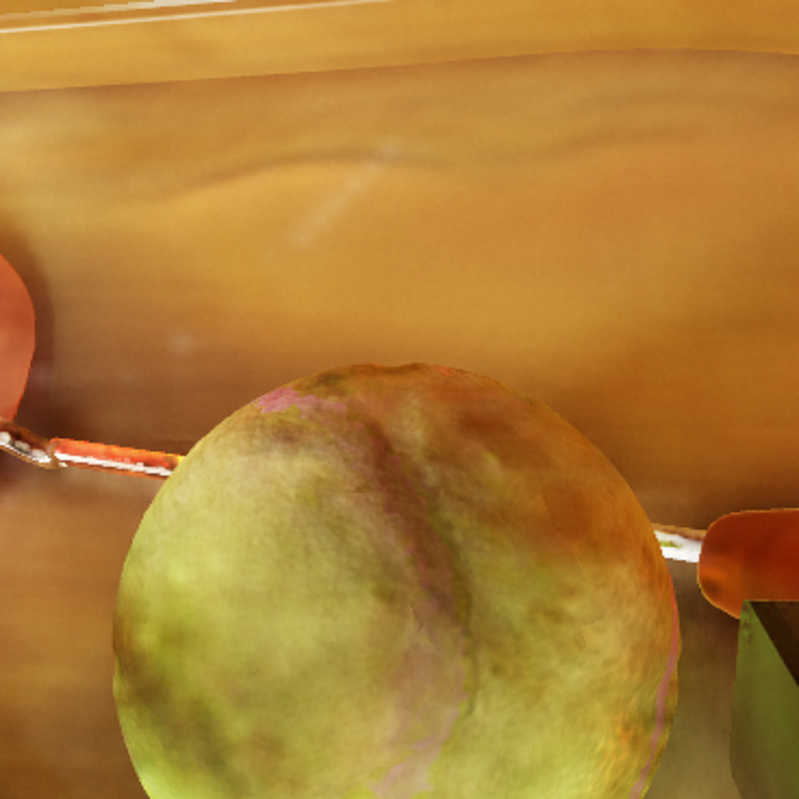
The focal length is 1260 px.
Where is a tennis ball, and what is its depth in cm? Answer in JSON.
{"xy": [307, 724], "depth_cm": 11.3}
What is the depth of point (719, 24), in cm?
19.4
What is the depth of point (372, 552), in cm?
11.5
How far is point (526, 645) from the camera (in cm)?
11.5
